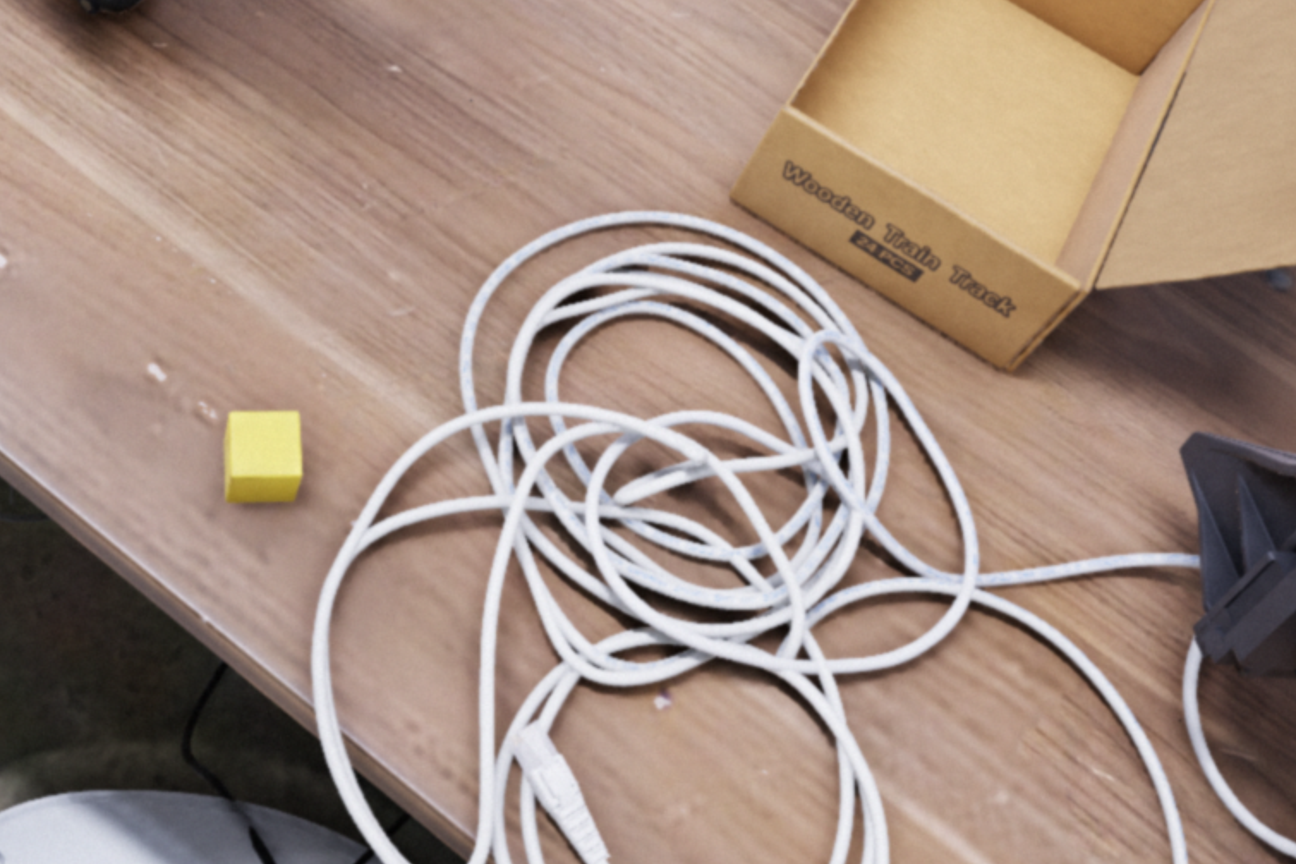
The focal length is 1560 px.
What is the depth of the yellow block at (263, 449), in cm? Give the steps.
Physical size ≈ 3.3 cm
Edges: (263, 412), (263, 501)
Size in the image = 501 - 412 = 89 px
Depth = focal length · physical size / size in the image = 1560 · 3.3 / 89 = 57.8 cm
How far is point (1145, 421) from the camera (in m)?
0.661
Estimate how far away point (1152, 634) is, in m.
0.608
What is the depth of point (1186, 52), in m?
0.690
